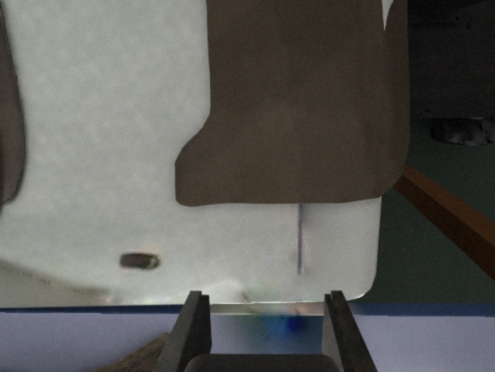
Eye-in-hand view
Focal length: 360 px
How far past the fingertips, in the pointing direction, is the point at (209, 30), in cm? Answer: Approximately 15.7 centimetres.
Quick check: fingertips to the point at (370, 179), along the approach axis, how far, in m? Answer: Around 0.159 metres forward.
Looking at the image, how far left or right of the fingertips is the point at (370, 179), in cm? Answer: Probably 8.1 centimetres right.
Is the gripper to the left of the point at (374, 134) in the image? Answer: Yes.
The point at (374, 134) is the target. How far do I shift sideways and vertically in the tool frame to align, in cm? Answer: Shift 8.2 centimetres right and 4.3 centimetres up.
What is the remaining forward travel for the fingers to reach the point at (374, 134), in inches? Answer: Around 6.3 inches to go.
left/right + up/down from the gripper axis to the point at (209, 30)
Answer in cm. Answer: You'd move 4.1 centimetres left and 11.6 centimetres up.
